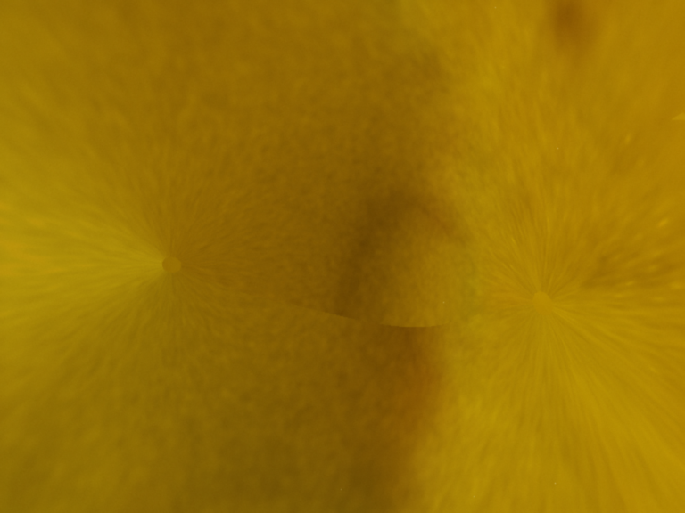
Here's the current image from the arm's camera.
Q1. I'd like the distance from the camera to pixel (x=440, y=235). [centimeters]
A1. The camera is 12.1 cm from pixel (x=440, y=235).

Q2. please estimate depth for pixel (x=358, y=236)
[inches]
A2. That's 6.2 in.

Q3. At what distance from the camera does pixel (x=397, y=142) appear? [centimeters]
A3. Looks like 12.6 cm.

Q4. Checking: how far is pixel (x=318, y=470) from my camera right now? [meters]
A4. Around 0.090 m.

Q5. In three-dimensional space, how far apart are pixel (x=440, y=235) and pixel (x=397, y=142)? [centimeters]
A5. 6.0 cm or so.

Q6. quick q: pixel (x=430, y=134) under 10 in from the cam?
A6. yes

